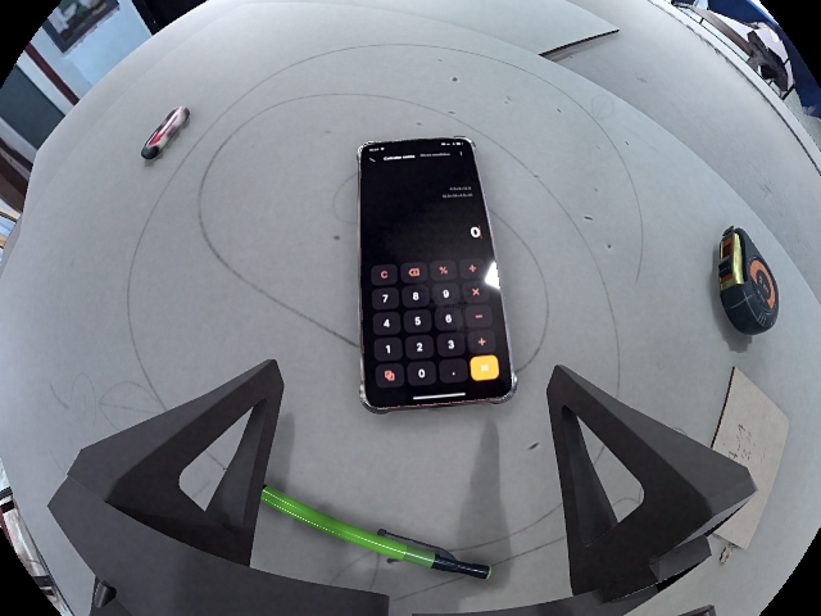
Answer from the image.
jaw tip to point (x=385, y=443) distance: 2.4 in
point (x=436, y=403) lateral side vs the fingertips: right
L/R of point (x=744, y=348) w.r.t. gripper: right
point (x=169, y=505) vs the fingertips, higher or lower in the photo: lower
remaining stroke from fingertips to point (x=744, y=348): 1.6 in
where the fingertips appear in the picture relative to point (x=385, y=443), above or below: above
